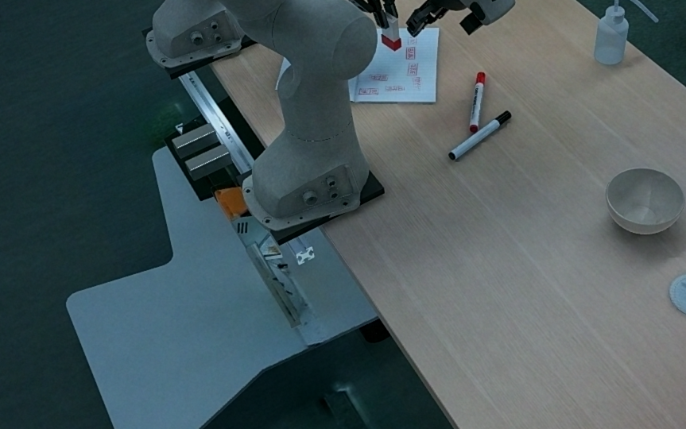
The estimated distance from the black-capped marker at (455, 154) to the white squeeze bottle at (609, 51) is 36 centimetres.
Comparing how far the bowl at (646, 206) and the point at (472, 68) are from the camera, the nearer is the bowl at (646, 206).
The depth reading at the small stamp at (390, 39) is 160 centimetres.
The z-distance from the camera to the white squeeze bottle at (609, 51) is 157 centimetres.
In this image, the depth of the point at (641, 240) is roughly 134 centimetres.
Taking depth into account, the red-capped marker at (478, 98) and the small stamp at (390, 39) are 20 centimetres apart.
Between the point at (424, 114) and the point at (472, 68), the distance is 15 centimetres.
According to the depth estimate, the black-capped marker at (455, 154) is 148 centimetres from the camera.
